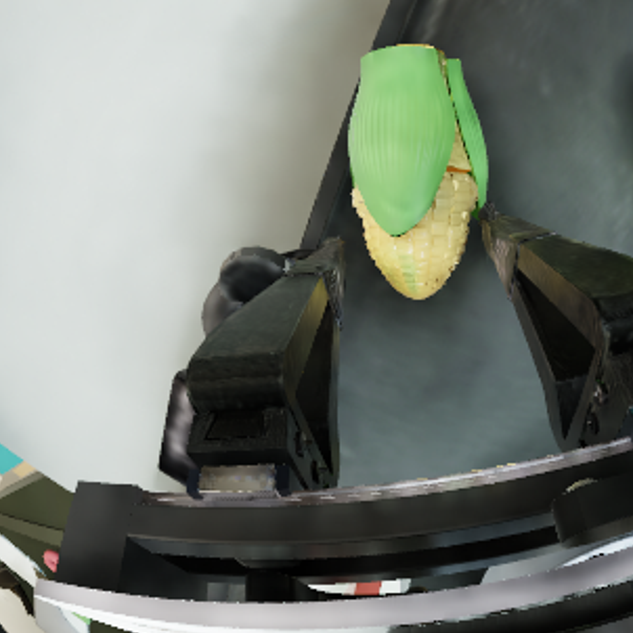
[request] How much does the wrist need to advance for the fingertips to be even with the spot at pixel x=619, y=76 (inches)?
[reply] About 2.0 in
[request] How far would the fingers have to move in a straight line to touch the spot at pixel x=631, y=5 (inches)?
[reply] About 5.9 in
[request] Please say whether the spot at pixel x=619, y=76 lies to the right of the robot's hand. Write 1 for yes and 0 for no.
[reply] 1
